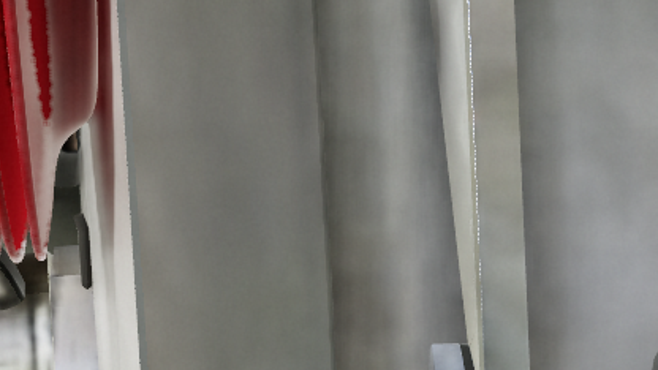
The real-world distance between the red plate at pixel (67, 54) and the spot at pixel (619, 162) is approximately 14.7 cm.
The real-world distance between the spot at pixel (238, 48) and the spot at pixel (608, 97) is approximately 10.2 cm.
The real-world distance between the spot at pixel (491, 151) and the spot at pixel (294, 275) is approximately 4.9 cm.
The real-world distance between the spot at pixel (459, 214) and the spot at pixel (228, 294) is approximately 5.3 cm.
